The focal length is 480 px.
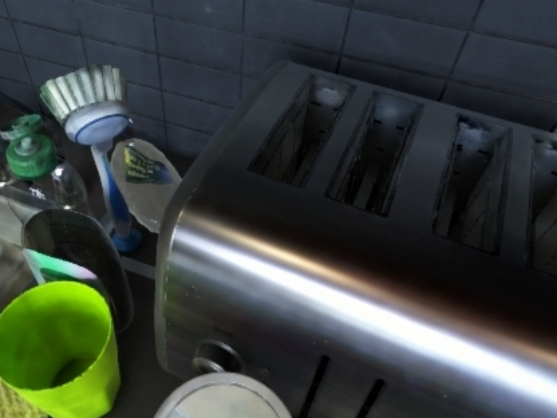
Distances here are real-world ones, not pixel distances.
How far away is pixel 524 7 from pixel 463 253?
8.67 inches

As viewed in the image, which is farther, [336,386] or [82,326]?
[82,326]

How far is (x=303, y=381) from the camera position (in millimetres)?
321

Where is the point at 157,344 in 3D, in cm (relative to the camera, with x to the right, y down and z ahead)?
(-9.8, 10.8, 37.4)

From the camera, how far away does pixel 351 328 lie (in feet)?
0.932

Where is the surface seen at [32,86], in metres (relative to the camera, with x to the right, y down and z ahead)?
(-0.335, -0.166, 0.613)

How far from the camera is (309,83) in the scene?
40.8 cm

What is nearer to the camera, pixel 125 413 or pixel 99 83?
pixel 99 83

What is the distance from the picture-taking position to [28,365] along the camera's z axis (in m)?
0.372

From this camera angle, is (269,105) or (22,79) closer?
(269,105)

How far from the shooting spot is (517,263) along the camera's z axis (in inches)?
11.46

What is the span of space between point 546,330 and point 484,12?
256 millimetres

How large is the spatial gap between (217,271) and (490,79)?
11.88 inches

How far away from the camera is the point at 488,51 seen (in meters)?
0.418

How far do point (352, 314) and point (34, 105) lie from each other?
0.567m

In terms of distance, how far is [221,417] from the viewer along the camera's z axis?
0.246 m

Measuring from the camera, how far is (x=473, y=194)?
1.380 ft
